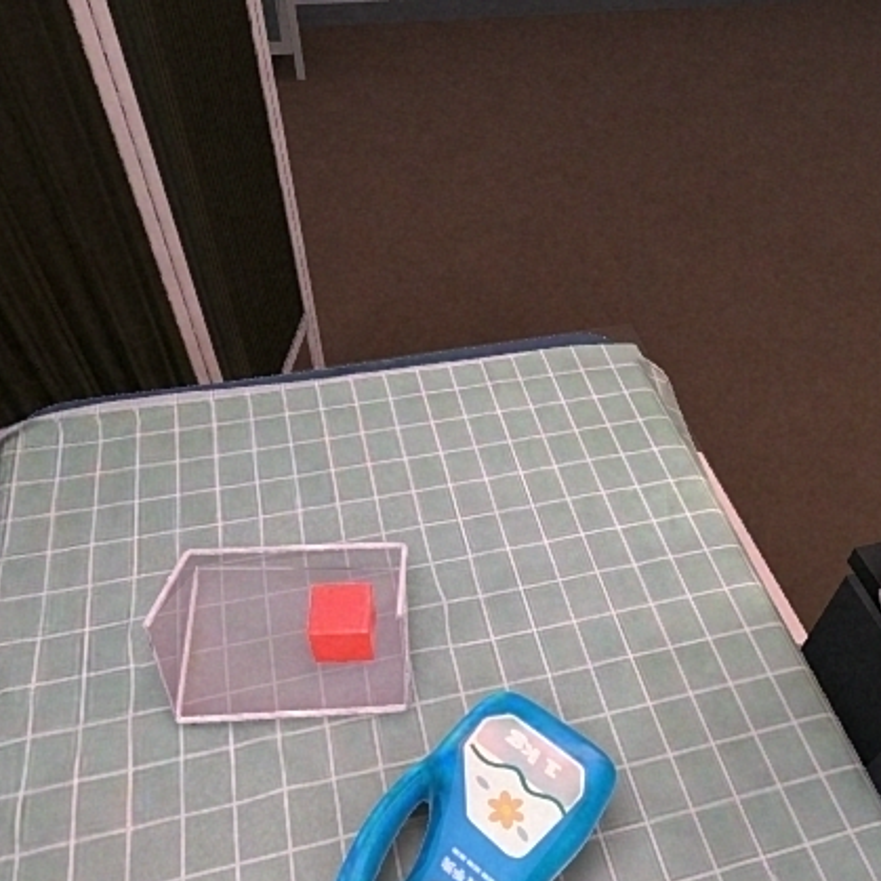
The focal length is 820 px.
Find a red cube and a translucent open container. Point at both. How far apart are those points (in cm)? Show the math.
Red cube: pixel (335, 610), depth: about 68.4 cm
Translucent open container: pixel (230, 600), depth: about 74.1 cm
Offset across the image: about 10.9 cm
Depth offset = 74.1 - 68.4 = 5.7 cm
Distance = sqrt(offset across the image^2 + depth offset^2) = sqrt(10.9^2 + 5.7^2) = 12.3 cm
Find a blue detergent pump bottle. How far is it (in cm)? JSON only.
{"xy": [518, 797], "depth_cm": 56.9}
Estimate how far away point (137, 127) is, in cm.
103.3
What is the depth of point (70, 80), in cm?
94.0
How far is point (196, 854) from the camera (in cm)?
60.4
